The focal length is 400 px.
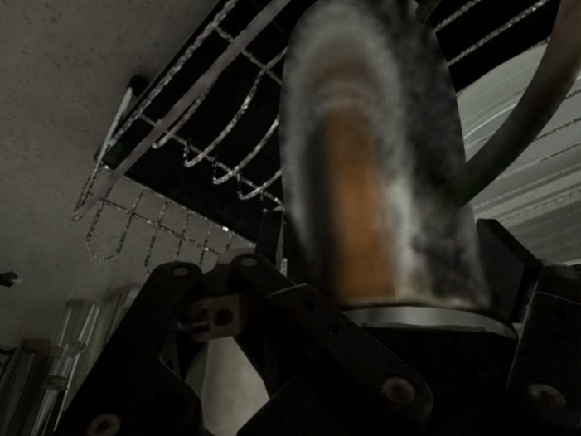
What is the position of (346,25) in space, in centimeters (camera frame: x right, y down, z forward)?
(2.4, -8.1, 16.7)

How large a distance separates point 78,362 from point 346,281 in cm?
117.0

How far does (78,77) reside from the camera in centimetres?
36.3

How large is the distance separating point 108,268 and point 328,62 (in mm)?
596

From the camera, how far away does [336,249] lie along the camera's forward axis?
116 millimetres

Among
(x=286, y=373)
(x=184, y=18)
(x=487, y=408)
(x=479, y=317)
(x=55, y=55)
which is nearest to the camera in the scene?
(x=487, y=408)

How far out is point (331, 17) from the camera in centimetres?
17.5

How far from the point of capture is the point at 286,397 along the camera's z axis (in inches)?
2.97

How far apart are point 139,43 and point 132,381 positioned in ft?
1.084

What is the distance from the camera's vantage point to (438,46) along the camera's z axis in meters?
0.175

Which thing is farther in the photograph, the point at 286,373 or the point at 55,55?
the point at 55,55

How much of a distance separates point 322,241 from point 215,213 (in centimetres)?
32.9

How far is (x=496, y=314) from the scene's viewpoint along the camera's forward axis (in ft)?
0.337

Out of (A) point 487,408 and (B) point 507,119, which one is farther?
(B) point 507,119

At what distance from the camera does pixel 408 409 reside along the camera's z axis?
0.214 feet

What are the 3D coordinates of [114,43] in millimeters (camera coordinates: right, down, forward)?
(-148, -147, 336)

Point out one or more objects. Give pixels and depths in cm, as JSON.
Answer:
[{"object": "metal drinkware container", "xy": [376, 258], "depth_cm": 10.8}]

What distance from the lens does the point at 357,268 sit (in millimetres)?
108
